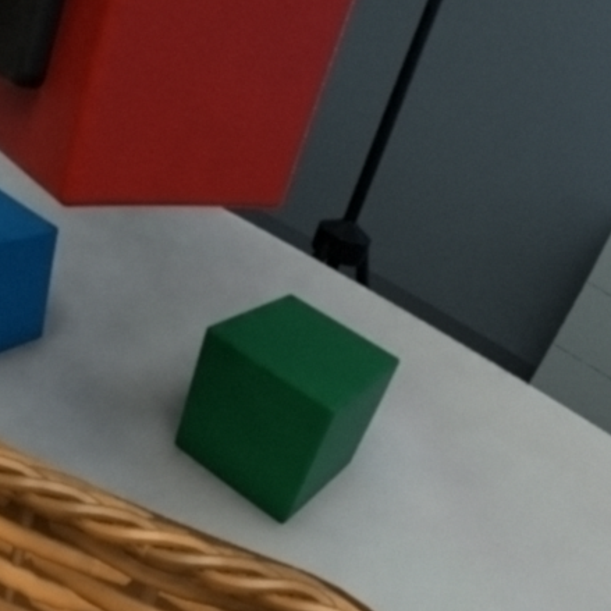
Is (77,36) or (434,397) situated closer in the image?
(77,36)

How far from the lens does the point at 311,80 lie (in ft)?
0.372

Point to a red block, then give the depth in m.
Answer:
[144,91], 0.090 m

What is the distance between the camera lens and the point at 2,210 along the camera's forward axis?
0.709 ft

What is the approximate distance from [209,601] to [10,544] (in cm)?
3.8

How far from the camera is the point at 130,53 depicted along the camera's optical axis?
8.4 cm

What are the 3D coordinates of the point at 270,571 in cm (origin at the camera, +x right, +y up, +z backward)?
(-0.6, -4.3, -9.5)

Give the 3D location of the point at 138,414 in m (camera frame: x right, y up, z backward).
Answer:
(-0.061, -0.039, -0.222)

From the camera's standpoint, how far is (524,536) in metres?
0.230

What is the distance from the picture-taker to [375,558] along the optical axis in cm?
19.6

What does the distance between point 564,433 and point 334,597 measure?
260 mm

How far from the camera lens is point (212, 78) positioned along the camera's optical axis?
97 mm

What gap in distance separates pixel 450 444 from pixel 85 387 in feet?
0.517

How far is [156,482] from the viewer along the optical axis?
7.68 inches

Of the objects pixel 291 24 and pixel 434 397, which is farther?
pixel 434 397

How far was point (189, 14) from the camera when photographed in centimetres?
8.8

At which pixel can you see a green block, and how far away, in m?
(292,376), 0.183 m

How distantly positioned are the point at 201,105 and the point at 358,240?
0.781 meters

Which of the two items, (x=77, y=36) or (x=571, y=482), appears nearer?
(x=77, y=36)
